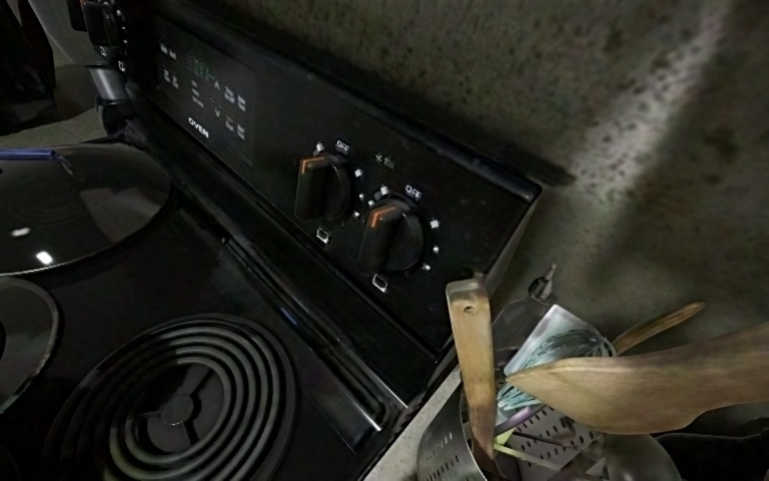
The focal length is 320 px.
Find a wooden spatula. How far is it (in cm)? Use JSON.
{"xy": [637, 393], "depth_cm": 12.0}
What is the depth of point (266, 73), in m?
0.286
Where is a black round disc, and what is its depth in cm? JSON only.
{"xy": [62, 190], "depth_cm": 45.6}
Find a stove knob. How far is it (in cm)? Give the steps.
Position in the image: (392, 241)
Opposite edges: (387, 268), (399, 200)
Span in the image = sqrt((399 - 387)**2 + (268 - 200)**2) = 69 px
True span ~ 5.2 cm
Depth = focal length * true span / span in the image = 320 * 5.2 / 69 = 24.1 cm
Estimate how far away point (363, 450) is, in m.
0.331
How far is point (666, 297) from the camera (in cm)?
24.9
